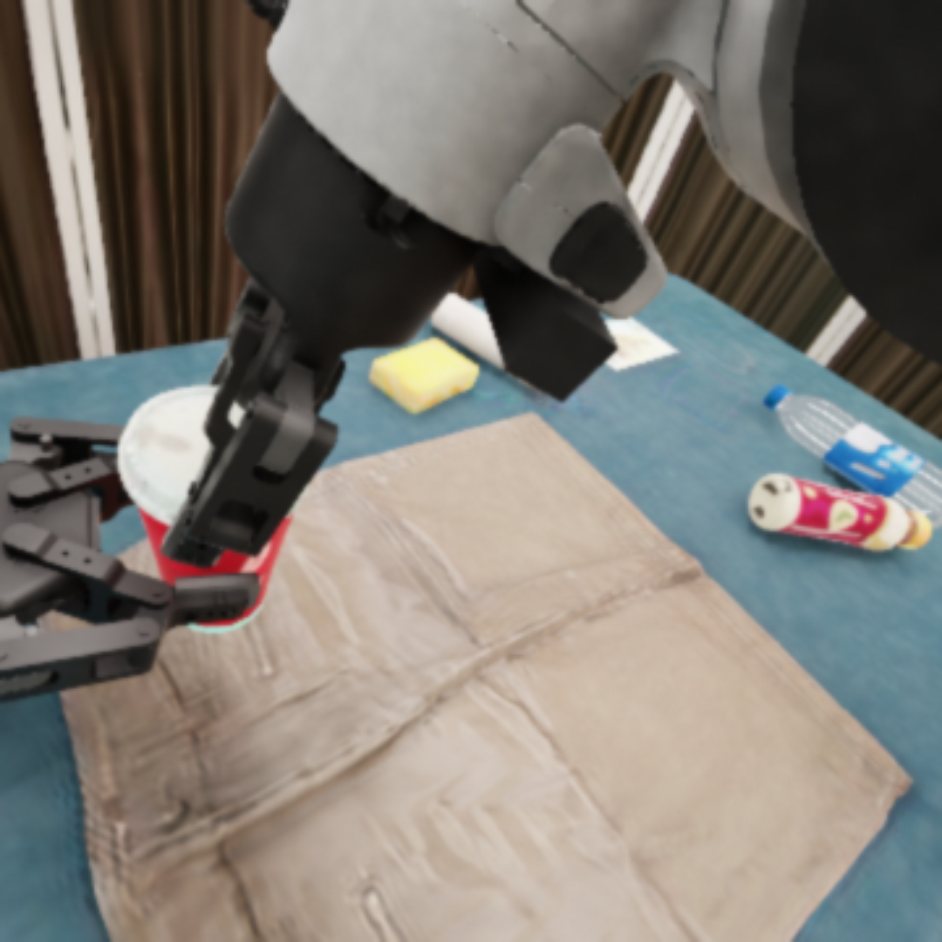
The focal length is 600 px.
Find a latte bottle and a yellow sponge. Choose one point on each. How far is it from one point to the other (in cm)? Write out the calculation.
Latte bottle: at (851, 508), depth: about 57.8 cm
Yellow sponge: at (414, 367), depth: about 62.4 cm
Difference in the image plane: about 44.4 cm
Depth difference = 62.4 - 57.8 = 4.6 cm
Distance = sqrt(difference in the image plane^2 + depth difference^2) = sqrt(44.4^2 + 4.6^2) = 44.6 cm
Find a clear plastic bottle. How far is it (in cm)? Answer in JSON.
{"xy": [872, 456], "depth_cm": 67.0}
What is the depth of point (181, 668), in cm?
37.4
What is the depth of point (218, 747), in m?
0.346
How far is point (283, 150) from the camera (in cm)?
16.1
